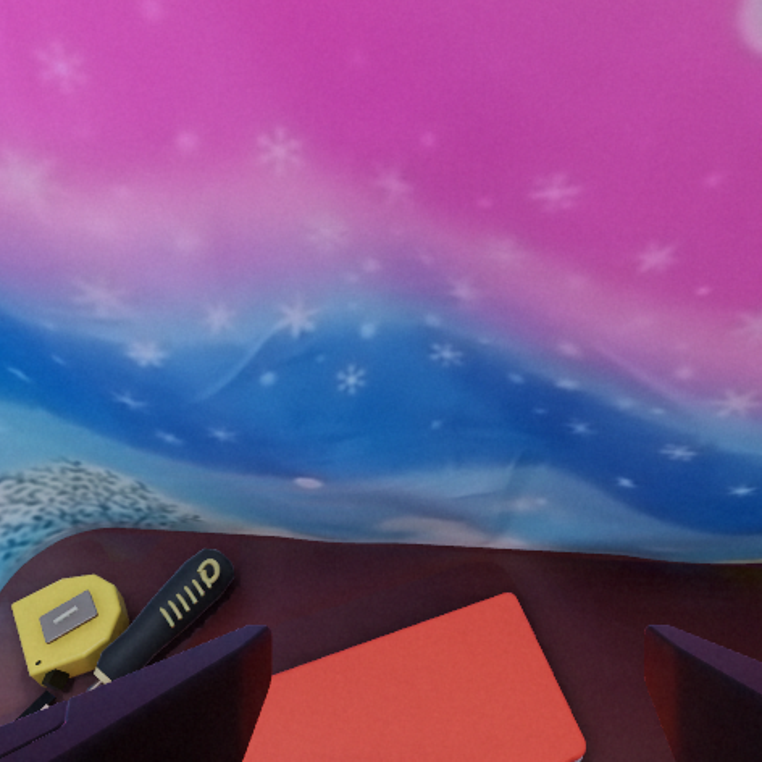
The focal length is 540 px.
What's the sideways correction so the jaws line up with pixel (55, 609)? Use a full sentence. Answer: Measured left/right from the fingertips, pixel (55, 609) sits 254 mm to the left.
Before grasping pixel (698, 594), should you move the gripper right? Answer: Yes
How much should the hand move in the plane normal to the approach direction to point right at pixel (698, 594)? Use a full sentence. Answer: Aligning the claw with pixel (698, 594) in the tool frame takes 185 mm to the right and 117 mm down.
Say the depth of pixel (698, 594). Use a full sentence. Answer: The distance from the camera to pixel (698, 594) is 408 mm.
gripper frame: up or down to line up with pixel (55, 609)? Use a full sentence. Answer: To aim directly at pixel (55, 609), the end effector must shift, in its own frame, down.
